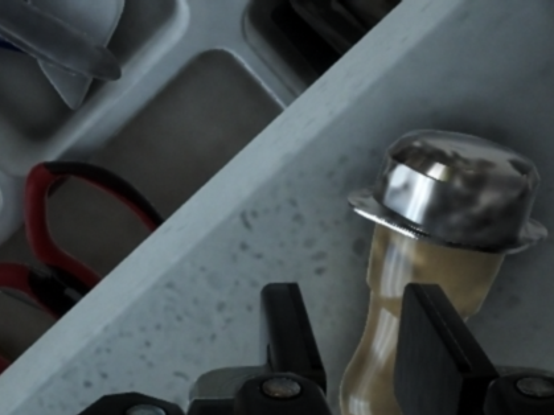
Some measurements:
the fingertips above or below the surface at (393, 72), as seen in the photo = below
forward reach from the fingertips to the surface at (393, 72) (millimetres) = 75
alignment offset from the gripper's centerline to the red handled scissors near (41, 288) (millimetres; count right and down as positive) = (-80, 63)
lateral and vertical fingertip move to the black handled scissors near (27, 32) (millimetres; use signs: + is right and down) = (-81, -27)
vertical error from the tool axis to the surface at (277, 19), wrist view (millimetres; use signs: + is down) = -26
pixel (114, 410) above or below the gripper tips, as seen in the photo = below
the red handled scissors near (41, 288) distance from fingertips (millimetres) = 204
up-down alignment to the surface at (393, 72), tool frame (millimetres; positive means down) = -33
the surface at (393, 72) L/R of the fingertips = right
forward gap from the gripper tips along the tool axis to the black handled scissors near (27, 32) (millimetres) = 187
